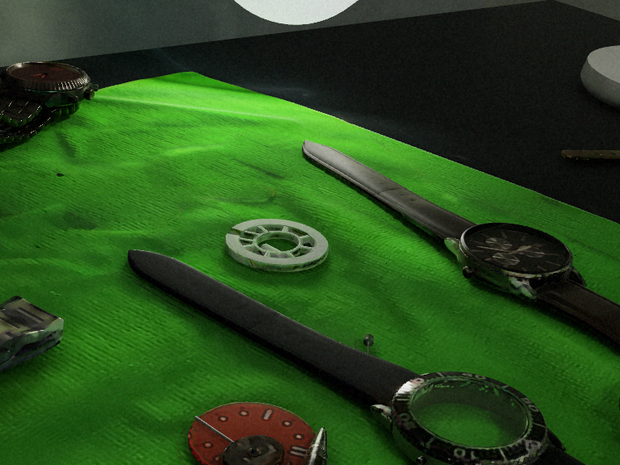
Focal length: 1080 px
Q1. Find which of the gold watch @ column 579, row 156 and the point at column 479, row 352 lies farther from the camera.
1: the gold watch @ column 579, row 156
2: the point at column 479, row 352
A1. 1

Q2. From the camera, how far is the small dark disc @ column 249, row 450?
1: 0.452 m
2: 0.164 m
3: 0.272 m
A2. 3

Q3. What's the range from the camera to the white plastic spacer ring @ column 264, row 257?
1: 0.736 m
2: 1.436 m
3: 0.377 m
A3. 3

Q4. Tell which is farther away: the empty watch case @ column 421, row 429 or the brown strap watch @ column 516, row 262.
1: the brown strap watch
2: the empty watch case
A4. 1

Q5. what is distance of the dark metal watch @ column 21, row 98 to the camera
1: 0.262 m
2: 0.468 m
A5. 2

Q6. In terms of depth, which comes first from the camera: the point at column 349, row 320 or the pointed utensil @ column 316, row 450?
1: the pointed utensil @ column 316, row 450
2: the point at column 349, row 320
A6. 1

